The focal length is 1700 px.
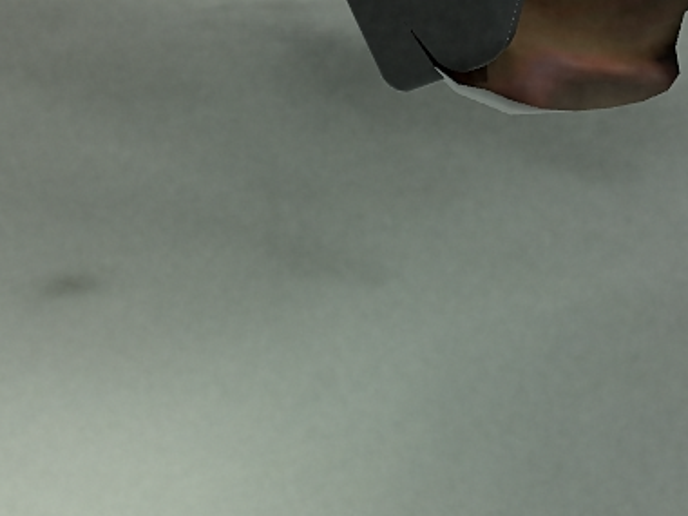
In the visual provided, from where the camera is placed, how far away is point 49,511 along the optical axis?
106mm

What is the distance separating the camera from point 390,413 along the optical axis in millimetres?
117

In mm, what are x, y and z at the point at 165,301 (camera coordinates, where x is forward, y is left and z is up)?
(137, 14, -4)

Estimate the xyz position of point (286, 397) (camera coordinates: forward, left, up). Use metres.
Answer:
(0.120, 0.004, -0.010)

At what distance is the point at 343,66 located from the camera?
20.4 centimetres

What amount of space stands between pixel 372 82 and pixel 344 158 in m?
0.028

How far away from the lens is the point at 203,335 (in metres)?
0.131

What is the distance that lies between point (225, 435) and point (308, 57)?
0.100 m

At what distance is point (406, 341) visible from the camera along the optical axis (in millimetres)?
128

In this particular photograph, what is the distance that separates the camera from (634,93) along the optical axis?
0.129 m

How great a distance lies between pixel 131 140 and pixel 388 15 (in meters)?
0.057

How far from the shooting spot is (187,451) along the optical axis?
0.370 ft

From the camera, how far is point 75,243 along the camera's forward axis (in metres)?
0.150

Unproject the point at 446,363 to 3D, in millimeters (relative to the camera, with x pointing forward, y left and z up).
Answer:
(124, -8, -8)

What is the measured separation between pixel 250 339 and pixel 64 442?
2.0 cm

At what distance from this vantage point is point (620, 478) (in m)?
0.107
